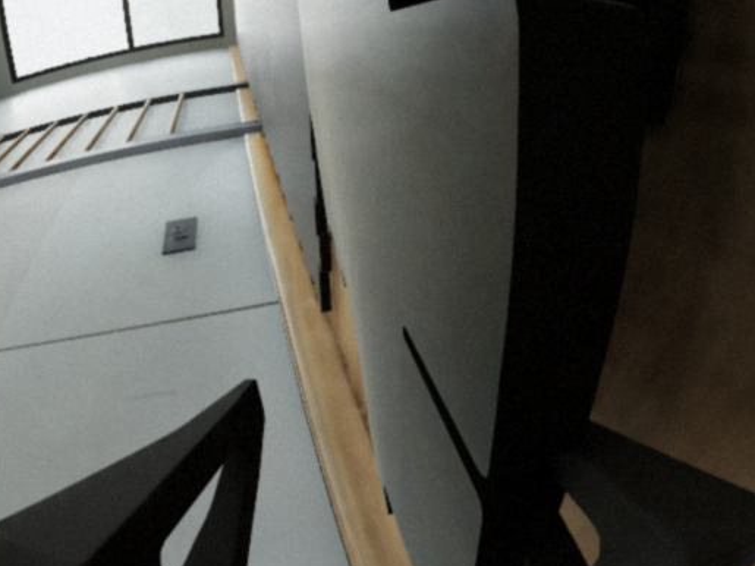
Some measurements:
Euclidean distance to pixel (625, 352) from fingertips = 3.6in.
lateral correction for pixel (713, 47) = Right.
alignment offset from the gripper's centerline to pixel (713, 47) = Right: 3.4in / up: 3.7in.
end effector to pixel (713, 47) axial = 0.5in.
